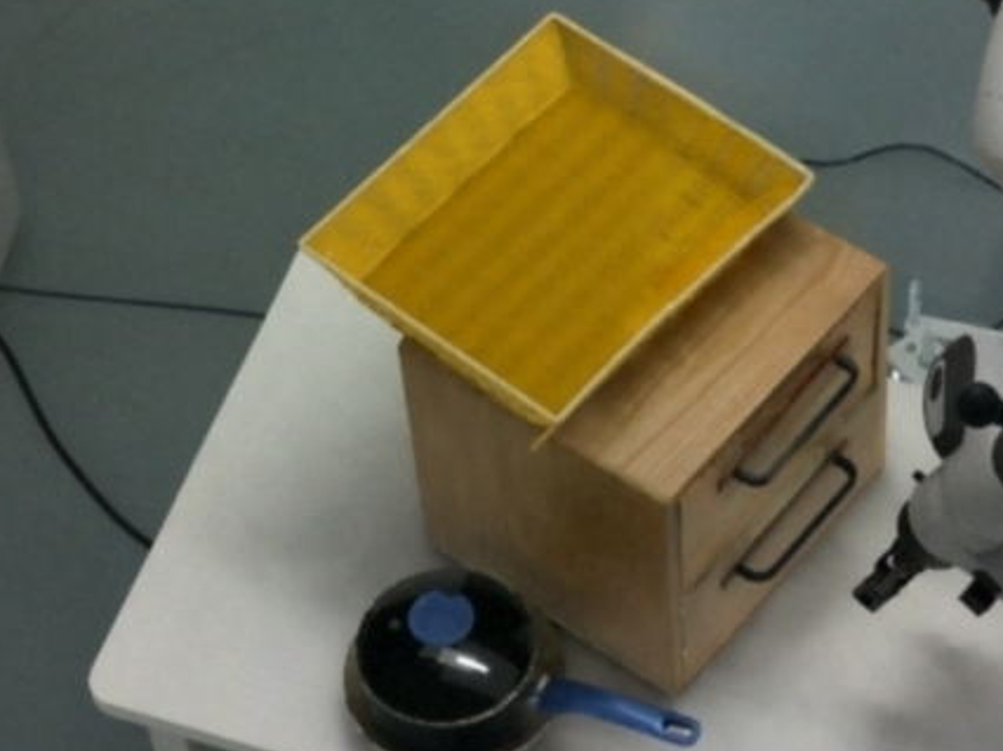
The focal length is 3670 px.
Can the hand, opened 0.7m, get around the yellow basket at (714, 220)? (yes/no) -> yes
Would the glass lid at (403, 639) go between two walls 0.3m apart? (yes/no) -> yes
